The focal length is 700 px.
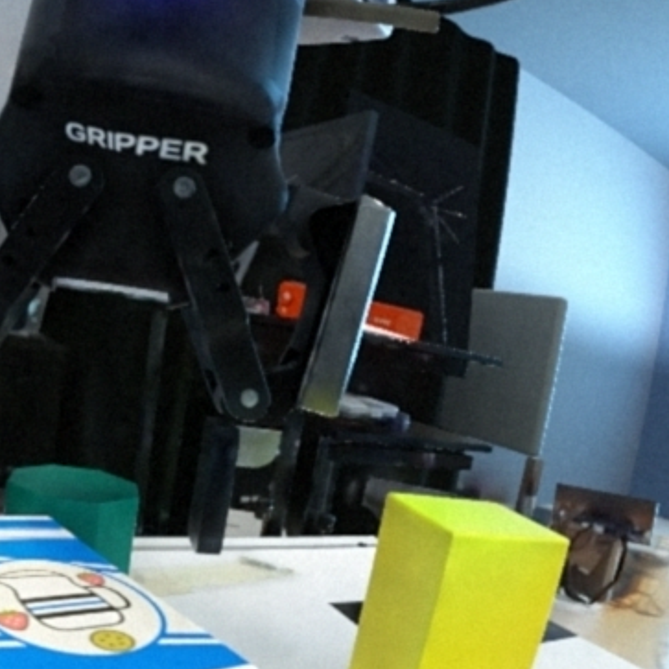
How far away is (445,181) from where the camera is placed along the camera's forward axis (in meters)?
1.801

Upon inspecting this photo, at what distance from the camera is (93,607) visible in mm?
104

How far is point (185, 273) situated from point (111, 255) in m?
0.020

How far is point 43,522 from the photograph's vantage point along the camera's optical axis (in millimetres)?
143

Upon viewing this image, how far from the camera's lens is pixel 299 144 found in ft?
5.498

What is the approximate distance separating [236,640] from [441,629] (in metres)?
0.088

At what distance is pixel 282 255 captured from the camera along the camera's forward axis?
1600 mm

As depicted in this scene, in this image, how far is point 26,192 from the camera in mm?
164

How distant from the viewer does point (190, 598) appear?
21.4 centimetres

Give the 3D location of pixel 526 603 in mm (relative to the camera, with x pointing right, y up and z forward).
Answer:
(40, -52, 131)

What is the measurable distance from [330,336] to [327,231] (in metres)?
0.029

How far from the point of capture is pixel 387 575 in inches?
5.57

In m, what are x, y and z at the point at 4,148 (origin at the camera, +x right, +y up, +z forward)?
(-0.081, 0.050, 0.162)

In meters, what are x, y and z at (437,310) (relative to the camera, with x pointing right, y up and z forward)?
(0.267, 0.065, 1.817)

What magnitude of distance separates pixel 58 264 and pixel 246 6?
0.260 feet

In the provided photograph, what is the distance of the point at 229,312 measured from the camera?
6.90 inches
